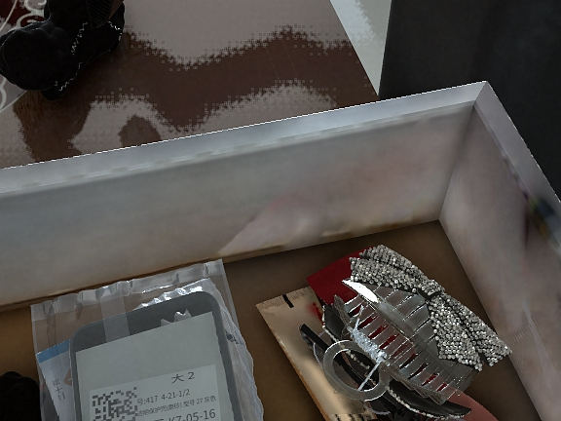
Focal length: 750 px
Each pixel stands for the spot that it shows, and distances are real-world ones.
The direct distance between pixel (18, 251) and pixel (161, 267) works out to 80 millimetres.
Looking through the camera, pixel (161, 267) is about 434 millimetres away.
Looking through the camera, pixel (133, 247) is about 411 millimetres away.
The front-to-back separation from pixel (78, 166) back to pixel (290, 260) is 88 millimetres.
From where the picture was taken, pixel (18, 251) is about 389 millimetres away.
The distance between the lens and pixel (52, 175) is 356 millimetres.
